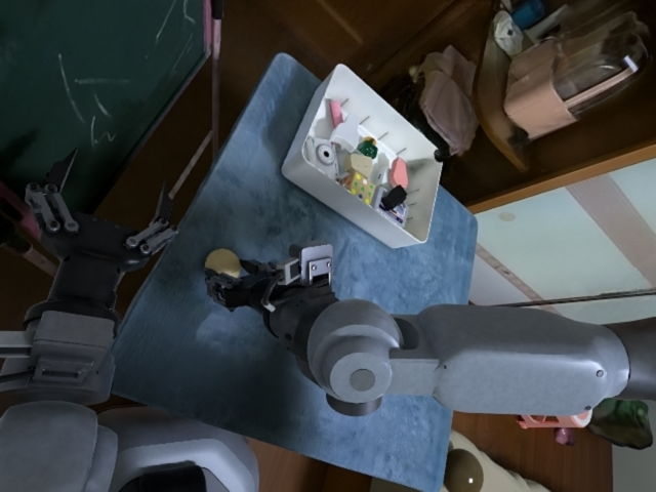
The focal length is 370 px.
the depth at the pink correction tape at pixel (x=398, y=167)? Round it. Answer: 32 inches or so.
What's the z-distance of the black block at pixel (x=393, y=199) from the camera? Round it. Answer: 31 inches.
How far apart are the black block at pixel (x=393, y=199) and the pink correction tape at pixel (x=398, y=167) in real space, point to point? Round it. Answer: Close to 4 inches.
